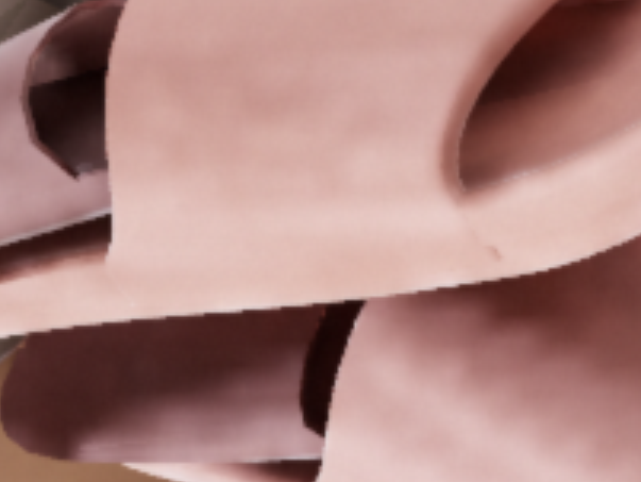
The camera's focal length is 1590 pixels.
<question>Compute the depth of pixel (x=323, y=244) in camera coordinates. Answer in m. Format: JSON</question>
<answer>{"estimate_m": 0.322}</answer>
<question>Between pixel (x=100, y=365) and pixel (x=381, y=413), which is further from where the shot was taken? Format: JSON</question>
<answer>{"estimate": "pixel (x=100, y=365)"}</answer>
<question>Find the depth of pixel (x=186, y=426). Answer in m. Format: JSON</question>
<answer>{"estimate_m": 0.441}</answer>
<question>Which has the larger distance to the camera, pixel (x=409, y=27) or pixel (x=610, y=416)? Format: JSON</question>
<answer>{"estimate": "pixel (x=610, y=416)"}</answer>
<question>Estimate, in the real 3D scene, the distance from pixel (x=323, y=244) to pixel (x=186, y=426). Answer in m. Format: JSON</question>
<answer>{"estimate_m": 0.134}</answer>
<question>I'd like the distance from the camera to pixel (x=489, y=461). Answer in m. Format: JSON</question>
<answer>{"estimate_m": 0.375}</answer>
